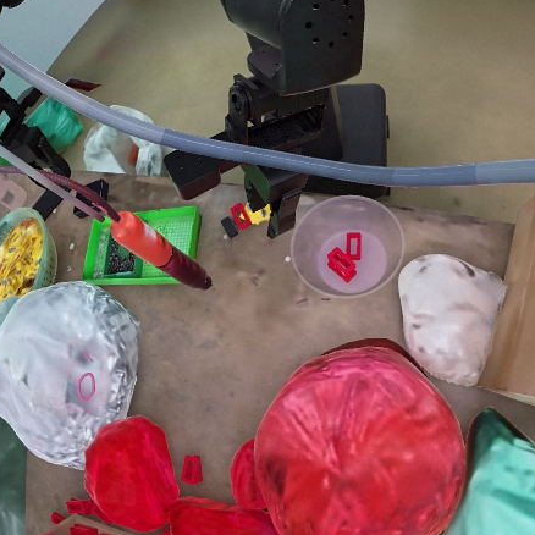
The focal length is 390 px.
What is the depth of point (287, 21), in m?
0.241
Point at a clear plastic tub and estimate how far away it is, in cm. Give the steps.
Position in the image: (374, 230)
Opposite edges: (291, 247), (405, 247)
Apparent size = 405 − 291 = 114 px
True size ≈ 16.9 cm
Distance from the camera = focal length × true size / apparent size = 390 × 16.9 / 114 = 57.8 cm
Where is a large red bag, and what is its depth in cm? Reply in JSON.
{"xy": [348, 480], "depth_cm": 37.9}
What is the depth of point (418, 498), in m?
0.391
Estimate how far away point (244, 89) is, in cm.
32.6
